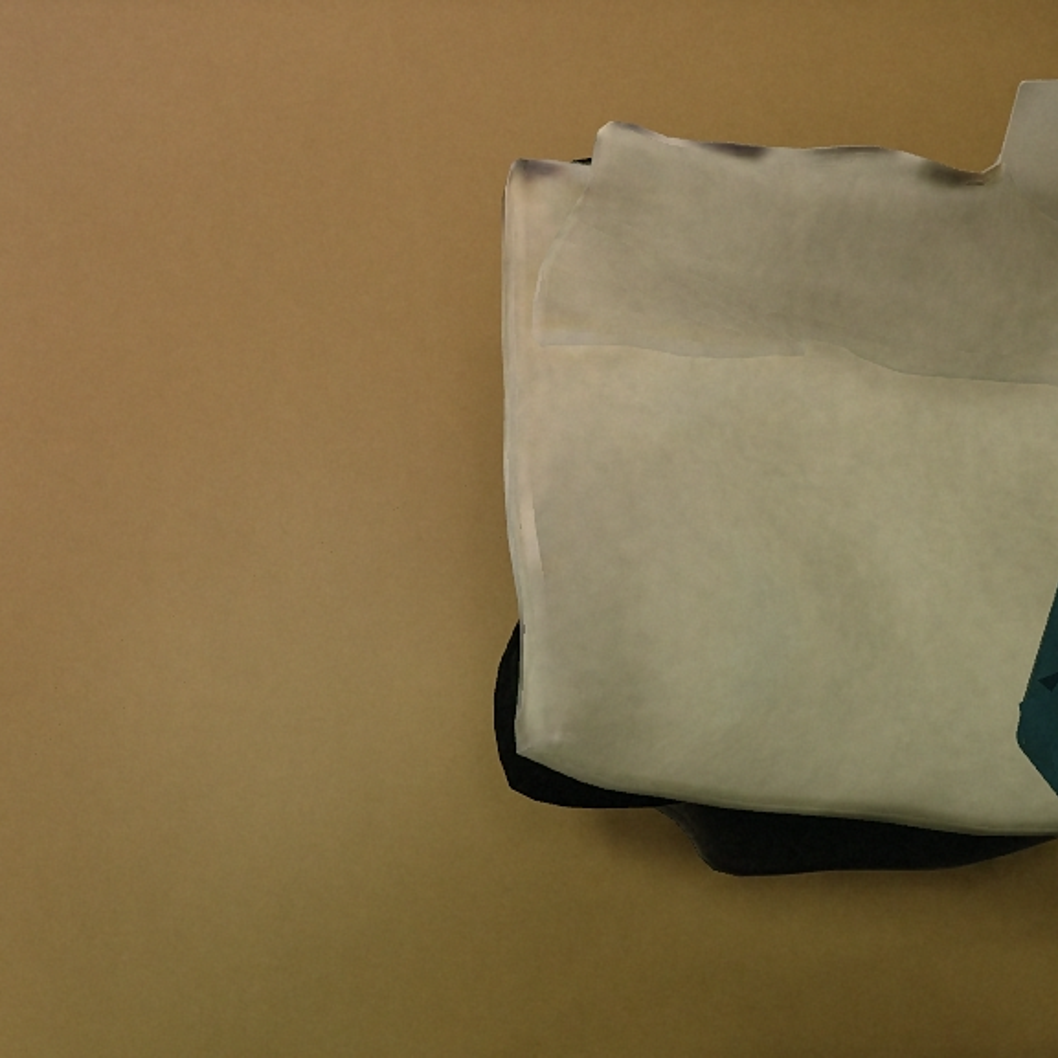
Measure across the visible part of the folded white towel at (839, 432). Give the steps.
Actual size ≈ 13.9 cm
Edges: (835, 147), (845, 817)
Apparent size = √((845 - 835)² + (817 - 147)²) = 670 px
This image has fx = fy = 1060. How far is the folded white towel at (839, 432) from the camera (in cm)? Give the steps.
Depth = focal length × actual size / apparent size = 1060 × 13.9 / 670 = 22.0 cm
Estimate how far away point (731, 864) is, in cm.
28.3
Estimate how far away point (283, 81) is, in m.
0.32
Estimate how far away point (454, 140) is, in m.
0.33
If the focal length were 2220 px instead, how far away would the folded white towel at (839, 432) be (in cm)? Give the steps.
Depth = focal length × actual size / apparent size = 2220 × 13.9 / 670 = 46.1 cm
